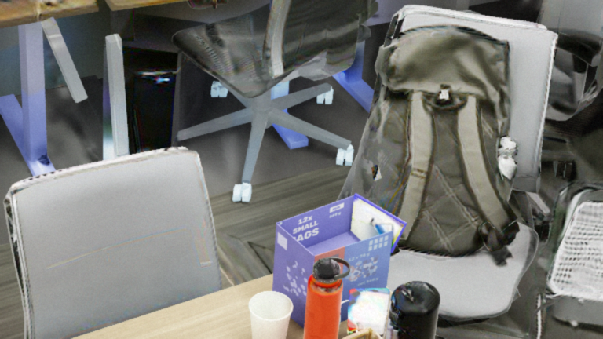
the black cylinder @ (x=405, y=319) depth from viewpoint (metres): 2.94
the spot at pixel (x=506, y=316) vs the orange container @ (x=322, y=322) closest: orange container @ (x=322, y=322)
lens-to-white cup @ (x=276, y=319) distance (metres): 2.95
